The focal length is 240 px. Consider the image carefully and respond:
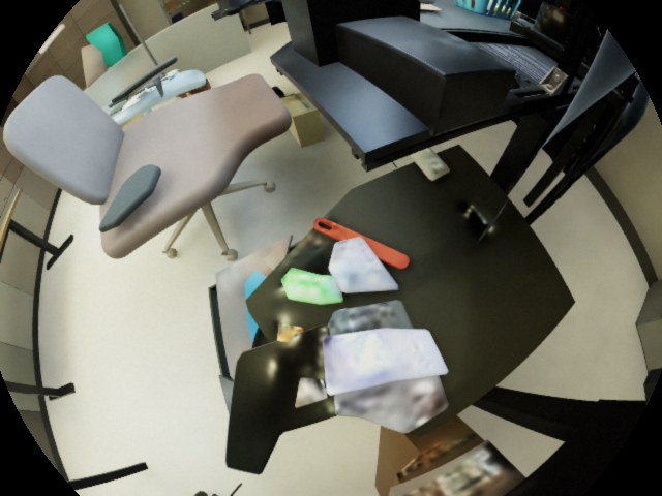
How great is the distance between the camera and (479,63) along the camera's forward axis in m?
0.089

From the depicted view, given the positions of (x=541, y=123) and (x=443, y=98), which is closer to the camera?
(x=443, y=98)

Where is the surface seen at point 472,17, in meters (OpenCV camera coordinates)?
(0.337, -0.551, 0.318)

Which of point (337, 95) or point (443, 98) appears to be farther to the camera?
point (337, 95)

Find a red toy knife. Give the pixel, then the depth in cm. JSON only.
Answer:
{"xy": [339, 235], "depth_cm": 39.2}

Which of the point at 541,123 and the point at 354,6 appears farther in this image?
the point at 541,123

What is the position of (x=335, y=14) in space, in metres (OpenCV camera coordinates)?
(0.003, -0.173, 0.122)

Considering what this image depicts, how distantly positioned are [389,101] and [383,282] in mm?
260

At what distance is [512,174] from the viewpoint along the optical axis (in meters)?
0.374

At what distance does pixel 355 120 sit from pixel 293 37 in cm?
14.2

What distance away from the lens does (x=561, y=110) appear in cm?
16.5

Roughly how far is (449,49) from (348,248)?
291 mm

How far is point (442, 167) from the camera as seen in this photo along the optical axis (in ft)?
1.359

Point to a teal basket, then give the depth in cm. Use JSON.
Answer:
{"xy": [460, 5], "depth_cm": 35.4}

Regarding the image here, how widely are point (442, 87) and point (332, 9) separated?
11.5 cm

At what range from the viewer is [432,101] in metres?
0.101

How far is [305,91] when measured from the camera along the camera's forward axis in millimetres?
147

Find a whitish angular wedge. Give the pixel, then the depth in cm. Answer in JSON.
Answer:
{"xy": [345, 258], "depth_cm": 35.2}

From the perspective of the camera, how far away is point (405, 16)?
0.440 ft

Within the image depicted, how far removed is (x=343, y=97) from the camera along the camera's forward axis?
0.136 m
